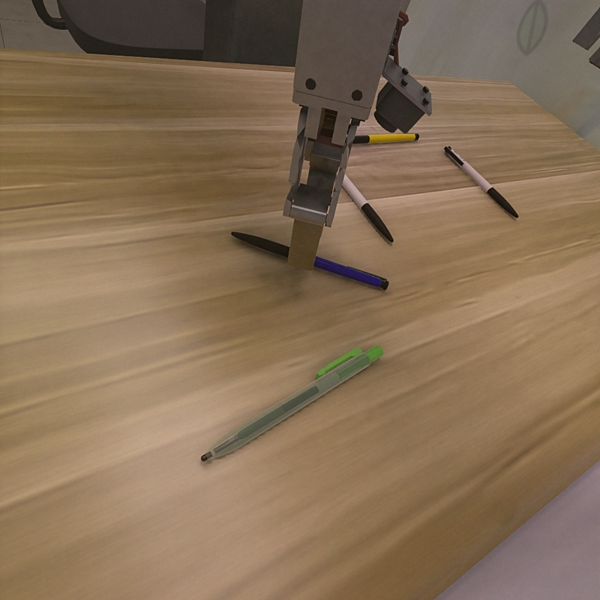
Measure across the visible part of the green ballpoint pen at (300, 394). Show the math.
Real size ≈ 14.5 cm
Edges: (200, 458), (379, 345)
Apparent size = √((379 - 200)² + (458 - 345)²) = 212 px
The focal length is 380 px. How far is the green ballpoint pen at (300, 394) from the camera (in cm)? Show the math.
Depth = focal length · real size / apparent size = 380 · 14.5 / 212 = 26.0 cm
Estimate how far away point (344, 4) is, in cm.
15.5
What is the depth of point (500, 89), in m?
0.758
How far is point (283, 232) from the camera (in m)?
0.345
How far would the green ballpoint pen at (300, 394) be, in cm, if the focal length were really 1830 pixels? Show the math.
Depth = focal length · real size / apparent size = 1830 · 14.5 / 212 = 125.2 cm
